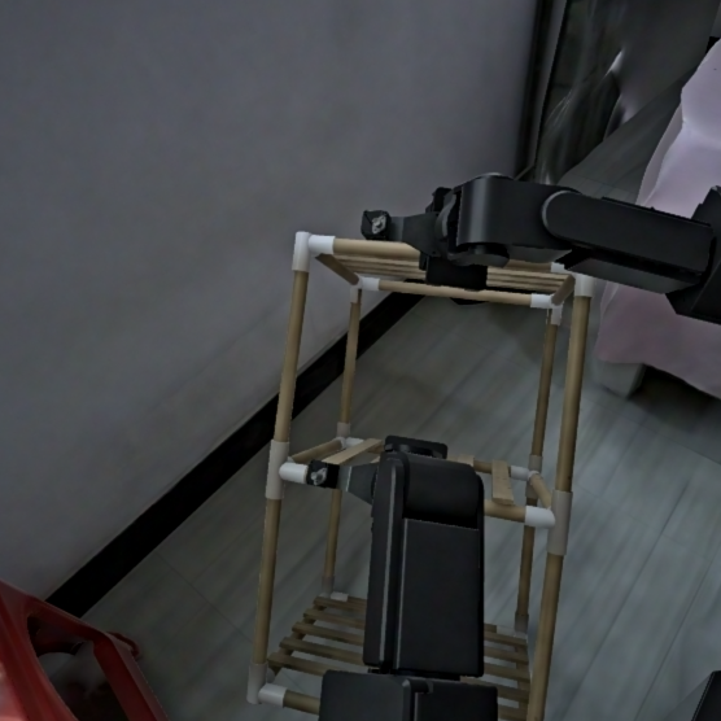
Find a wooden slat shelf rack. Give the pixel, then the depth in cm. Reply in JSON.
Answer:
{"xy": [558, 519], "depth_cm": 68.0}

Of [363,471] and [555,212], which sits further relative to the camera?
[363,471]

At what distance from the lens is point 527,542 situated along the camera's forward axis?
1002 millimetres

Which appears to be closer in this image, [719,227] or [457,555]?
[457,555]

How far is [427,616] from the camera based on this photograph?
0.444 m

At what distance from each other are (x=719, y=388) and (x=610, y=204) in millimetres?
774

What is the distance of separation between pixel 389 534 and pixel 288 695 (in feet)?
1.293

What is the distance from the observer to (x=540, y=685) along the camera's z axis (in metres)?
0.679

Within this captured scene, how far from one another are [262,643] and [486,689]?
1.276 ft

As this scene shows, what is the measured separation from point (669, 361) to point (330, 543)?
72.4 centimetres

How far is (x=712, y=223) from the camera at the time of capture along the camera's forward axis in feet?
1.832

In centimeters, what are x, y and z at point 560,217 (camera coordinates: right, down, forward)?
(17.1, -12.2, 53.7)

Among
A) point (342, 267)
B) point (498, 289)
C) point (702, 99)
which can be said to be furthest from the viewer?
point (498, 289)

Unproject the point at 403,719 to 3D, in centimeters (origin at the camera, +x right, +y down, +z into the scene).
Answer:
(2.6, 21.4, 38.3)

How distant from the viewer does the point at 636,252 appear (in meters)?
0.538

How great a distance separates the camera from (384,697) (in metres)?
0.397

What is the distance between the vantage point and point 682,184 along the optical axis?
3.336 feet

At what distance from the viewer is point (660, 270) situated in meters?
0.548
